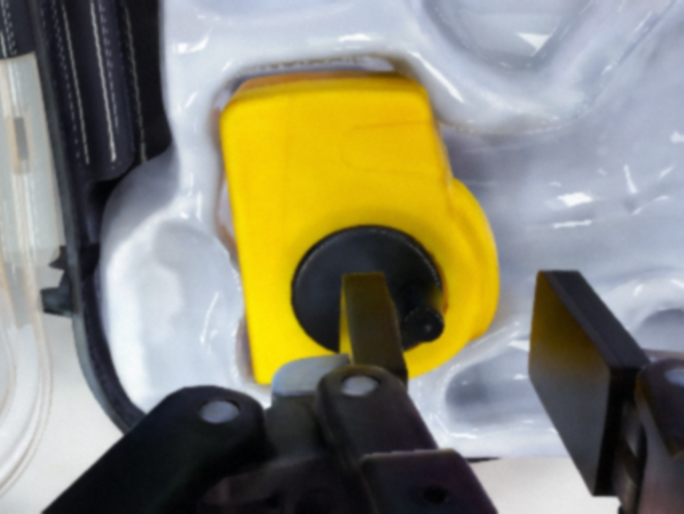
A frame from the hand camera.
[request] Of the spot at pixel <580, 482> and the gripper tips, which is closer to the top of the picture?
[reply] the gripper tips
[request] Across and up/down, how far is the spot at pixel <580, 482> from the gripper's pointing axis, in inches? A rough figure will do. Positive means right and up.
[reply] (2, -4)
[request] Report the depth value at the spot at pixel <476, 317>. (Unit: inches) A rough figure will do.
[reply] 8
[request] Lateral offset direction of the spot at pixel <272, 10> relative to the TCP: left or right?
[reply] left
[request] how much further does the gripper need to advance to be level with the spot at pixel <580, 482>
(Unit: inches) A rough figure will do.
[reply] 3
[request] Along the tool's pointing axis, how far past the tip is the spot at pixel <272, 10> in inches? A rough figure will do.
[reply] 1
